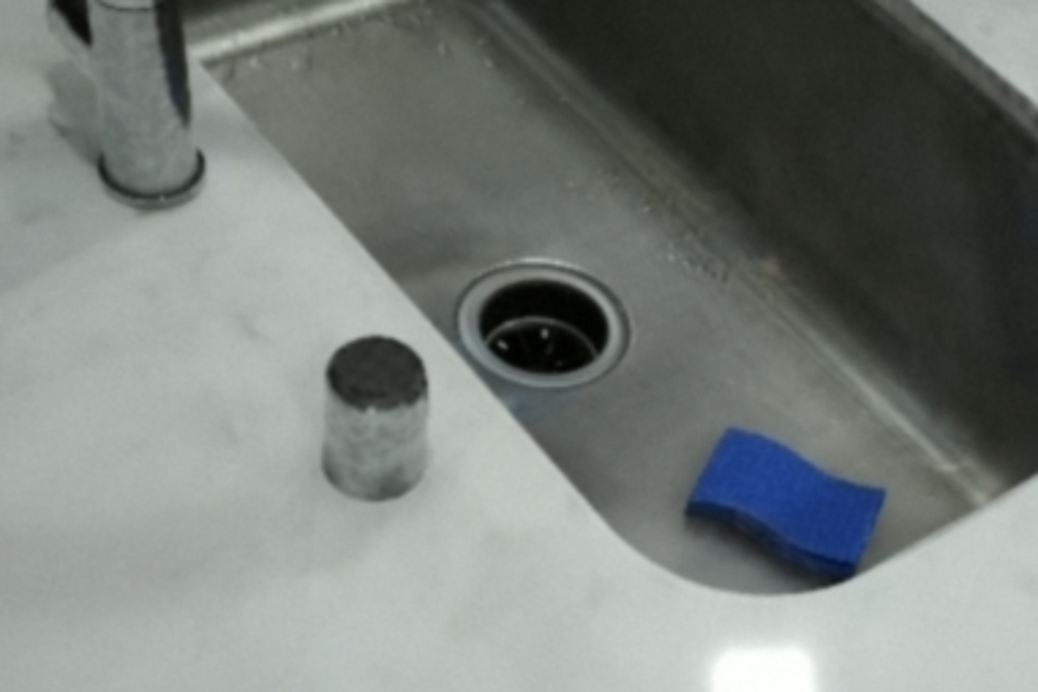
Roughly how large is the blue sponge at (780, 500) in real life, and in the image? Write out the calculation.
Physical size ≈ 11.2 cm
Opposite edges: (705, 467), (869, 539)
Size in pixels = sqrt((869 - 705)^2 + (539 - 467)^2) = 179 px
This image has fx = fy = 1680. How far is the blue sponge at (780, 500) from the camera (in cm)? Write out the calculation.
Distance = focal length * physical size / size in pixels = 1680 * 11.2 / 179 = 105.1 cm
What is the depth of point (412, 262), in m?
1.157
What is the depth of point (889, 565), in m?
0.754
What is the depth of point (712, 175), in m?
1.237
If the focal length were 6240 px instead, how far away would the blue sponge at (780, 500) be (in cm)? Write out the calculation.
Distance = focal length * physical size / size in pixels = 6240 * 11.2 / 179 = 390.4 cm
